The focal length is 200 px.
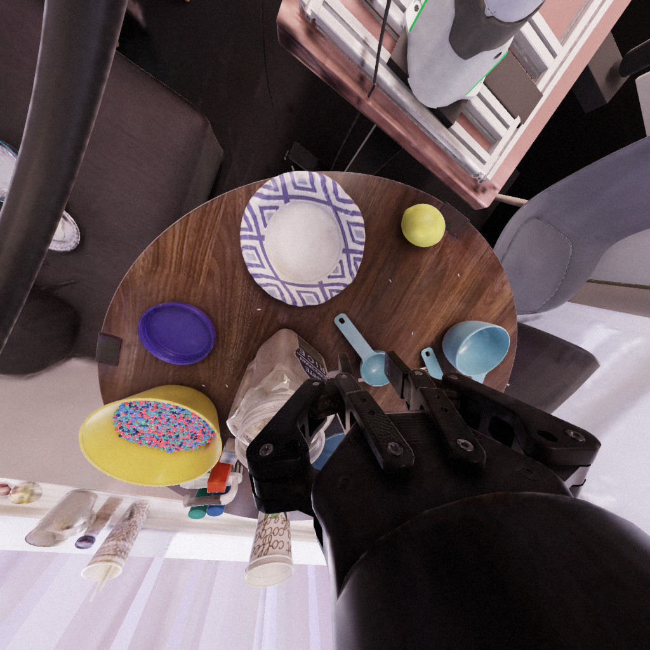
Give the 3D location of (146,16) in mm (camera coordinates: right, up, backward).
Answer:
(-760, 1311, -831)

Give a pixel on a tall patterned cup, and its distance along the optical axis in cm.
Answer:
(122, 532), 58.2 cm

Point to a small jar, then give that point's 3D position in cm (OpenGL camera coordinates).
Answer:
(103, 520), at (-67.1, -59.3, -59.1)

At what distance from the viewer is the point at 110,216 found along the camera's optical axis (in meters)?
0.741

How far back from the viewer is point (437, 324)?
0.346 m

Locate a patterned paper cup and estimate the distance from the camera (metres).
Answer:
(271, 565), 0.388 metres

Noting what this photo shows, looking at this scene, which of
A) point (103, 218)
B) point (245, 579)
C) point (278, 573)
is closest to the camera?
point (245, 579)

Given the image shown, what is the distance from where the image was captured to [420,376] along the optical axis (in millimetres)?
120

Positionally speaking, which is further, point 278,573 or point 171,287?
point 278,573

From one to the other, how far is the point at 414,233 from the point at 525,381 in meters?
1.238

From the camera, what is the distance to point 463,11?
261 mm

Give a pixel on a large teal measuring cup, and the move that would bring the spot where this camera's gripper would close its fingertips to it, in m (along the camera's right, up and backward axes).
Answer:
[490,340], offset (0.252, 0.005, -0.169)

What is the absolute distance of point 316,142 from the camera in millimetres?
1068

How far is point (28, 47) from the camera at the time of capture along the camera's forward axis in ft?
1.862

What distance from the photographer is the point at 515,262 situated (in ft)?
3.415

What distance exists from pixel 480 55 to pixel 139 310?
0.629m

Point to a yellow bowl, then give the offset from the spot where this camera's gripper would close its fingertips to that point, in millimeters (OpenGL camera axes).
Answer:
(98,440), offset (-356, -132, -106)

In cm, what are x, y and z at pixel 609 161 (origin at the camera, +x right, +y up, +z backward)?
(111.1, 63.8, -76.2)

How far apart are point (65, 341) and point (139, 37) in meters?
1.354

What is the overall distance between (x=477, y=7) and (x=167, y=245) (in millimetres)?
498

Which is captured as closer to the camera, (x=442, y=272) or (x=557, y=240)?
(x=442, y=272)

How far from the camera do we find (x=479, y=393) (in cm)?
10.3
